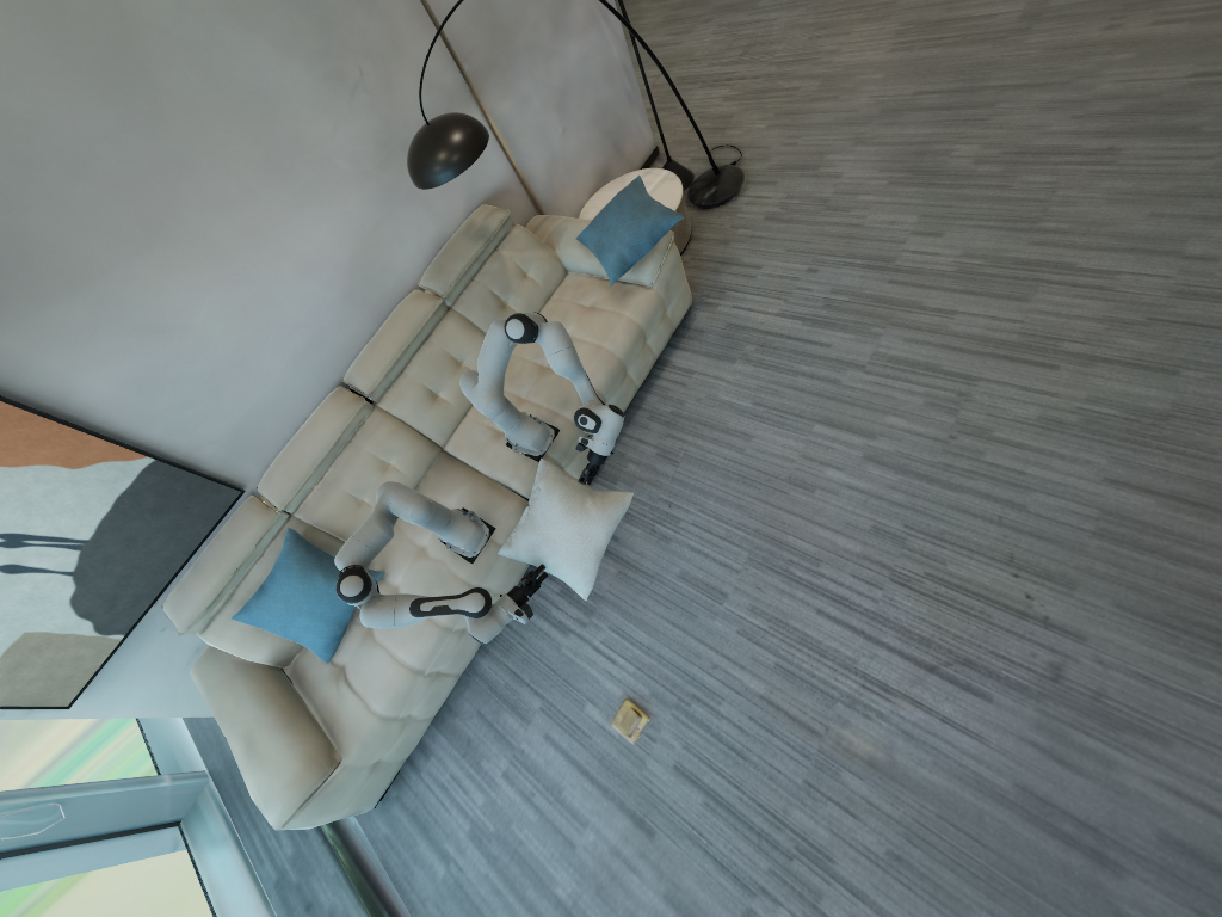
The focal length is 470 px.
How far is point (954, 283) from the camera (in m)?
2.156
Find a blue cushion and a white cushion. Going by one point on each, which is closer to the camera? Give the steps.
Blue cushion: at (621, 220), depth ≈ 217.7 cm
White cushion: at (557, 541), depth ≈ 173.3 cm
Depths: 173.3 < 217.7
Closer: white cushion
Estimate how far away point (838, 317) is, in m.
2.300
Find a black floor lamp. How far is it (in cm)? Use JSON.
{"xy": [458, 143], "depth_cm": 183.8}
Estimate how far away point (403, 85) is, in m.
2.034
